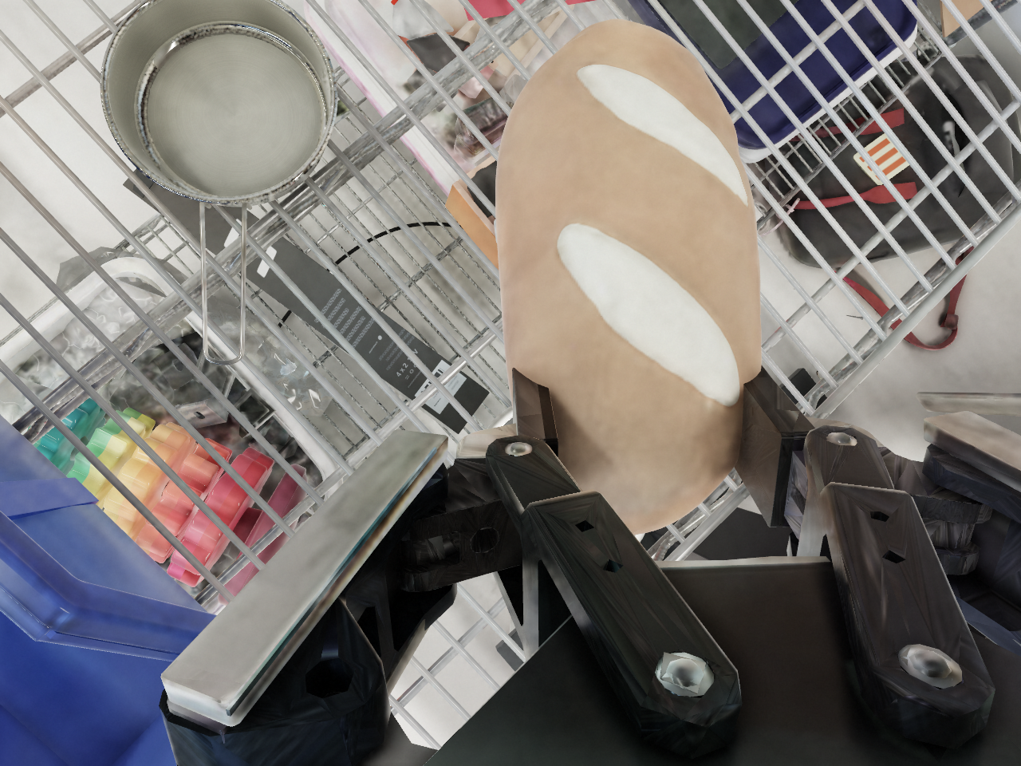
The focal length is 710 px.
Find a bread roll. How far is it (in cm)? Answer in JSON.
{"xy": [612, 282], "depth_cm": 14.8}
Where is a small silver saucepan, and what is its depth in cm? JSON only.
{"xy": [194, 69], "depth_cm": 33.6}
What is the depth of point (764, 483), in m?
0.144
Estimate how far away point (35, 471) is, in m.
0.288
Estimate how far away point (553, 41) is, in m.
0.802
